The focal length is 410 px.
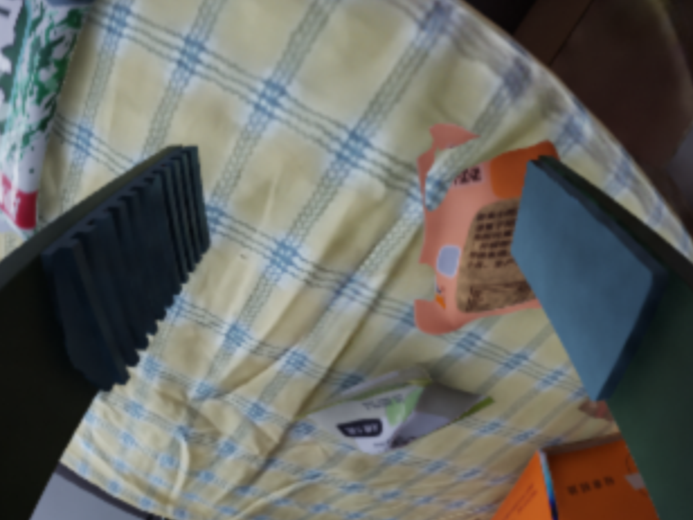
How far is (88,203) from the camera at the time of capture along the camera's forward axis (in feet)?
0.171

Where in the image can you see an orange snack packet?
(451,246)

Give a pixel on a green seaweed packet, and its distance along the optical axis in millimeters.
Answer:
(10,59), 96 millimeters

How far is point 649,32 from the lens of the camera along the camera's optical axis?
0.299 meters

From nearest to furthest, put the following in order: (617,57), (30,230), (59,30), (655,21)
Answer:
(59,30) → (30,230) → (655,21) → (617,57)

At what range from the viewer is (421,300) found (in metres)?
0.155

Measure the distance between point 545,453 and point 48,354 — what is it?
0.265m

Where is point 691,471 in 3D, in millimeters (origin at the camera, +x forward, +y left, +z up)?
(30, -38, -25)

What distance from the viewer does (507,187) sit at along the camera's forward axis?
11.9cm

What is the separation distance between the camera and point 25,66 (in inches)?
3.80

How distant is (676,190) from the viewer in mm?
260

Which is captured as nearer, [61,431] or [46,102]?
[61,431]

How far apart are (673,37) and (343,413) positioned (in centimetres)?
43.5

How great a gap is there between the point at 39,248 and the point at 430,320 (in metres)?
0.138

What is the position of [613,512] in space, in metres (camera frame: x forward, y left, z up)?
(0.173, -0.156, -0.155)

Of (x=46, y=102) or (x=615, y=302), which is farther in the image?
(x=46, y=102)

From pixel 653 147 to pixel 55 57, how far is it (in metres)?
0.393

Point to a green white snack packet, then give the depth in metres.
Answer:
(379, 419), 0.167 metres

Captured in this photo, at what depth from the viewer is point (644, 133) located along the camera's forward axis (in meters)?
0.277

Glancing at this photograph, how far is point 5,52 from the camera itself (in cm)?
9.4
